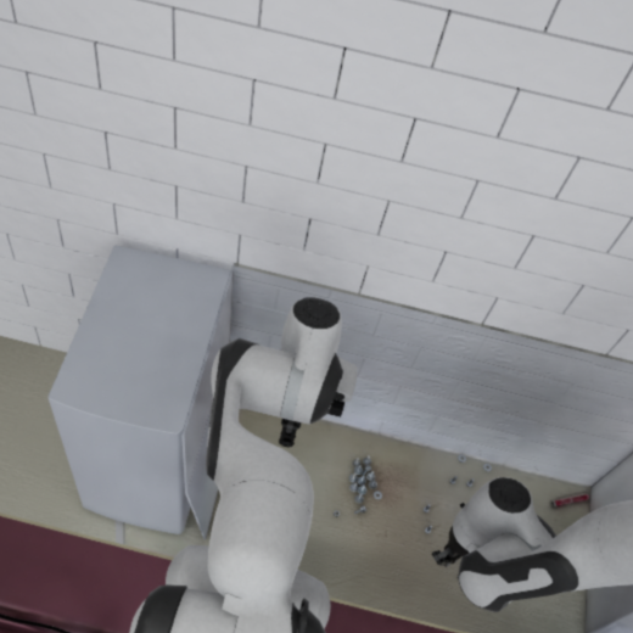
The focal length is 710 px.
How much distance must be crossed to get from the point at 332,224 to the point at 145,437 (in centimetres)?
46.4

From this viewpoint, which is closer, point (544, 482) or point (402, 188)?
point (402, 188)

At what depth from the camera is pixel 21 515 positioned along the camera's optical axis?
1415 mm

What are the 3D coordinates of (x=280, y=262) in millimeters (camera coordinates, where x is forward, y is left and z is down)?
(1278, 65, -96)

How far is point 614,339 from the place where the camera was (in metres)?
1.268

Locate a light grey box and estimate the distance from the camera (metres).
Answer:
(123, 360), 1.152 metres

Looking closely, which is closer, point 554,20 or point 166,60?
point 554,20

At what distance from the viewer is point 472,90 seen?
95.5 centimetres

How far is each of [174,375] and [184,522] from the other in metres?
0.428

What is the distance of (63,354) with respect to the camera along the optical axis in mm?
1662

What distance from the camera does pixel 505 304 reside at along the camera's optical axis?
1.253m

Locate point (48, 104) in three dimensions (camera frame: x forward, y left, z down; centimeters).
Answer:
(110.0, 41.6, -32.8)

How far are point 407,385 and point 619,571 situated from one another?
628 millimetres

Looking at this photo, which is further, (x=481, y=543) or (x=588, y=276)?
(x=481, y=543)

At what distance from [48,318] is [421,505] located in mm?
938

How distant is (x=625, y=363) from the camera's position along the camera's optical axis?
1308 millimetres

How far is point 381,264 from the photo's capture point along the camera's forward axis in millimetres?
1234

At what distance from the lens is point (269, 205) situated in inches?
46.31
